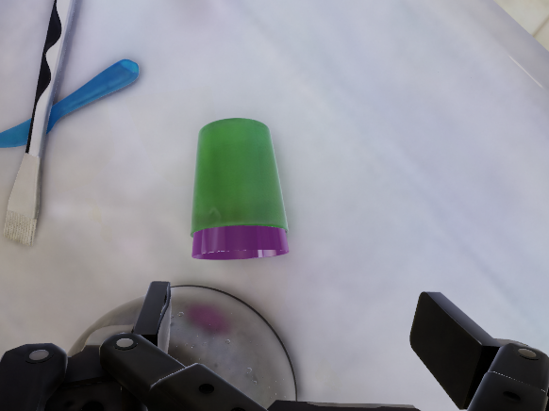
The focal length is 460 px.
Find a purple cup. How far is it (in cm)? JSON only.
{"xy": [222, 248], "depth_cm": 32.5}
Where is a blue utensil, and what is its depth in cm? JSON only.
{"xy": [130, 69], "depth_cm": 40.4}
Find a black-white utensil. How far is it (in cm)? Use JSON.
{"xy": [19, 209], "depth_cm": 44.2}
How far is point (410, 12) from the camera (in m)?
0.217
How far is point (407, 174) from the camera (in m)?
0.354
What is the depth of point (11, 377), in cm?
9.4
